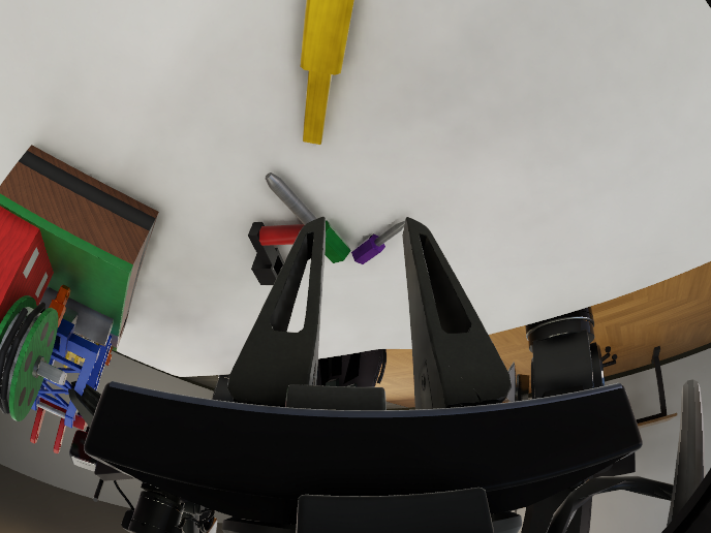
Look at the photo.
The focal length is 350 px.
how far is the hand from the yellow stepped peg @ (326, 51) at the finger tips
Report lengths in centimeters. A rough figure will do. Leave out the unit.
7
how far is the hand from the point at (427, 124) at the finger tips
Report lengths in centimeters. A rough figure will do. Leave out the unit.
6
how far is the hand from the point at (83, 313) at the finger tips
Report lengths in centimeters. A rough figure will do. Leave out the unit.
31
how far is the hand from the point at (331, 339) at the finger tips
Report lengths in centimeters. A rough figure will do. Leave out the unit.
28
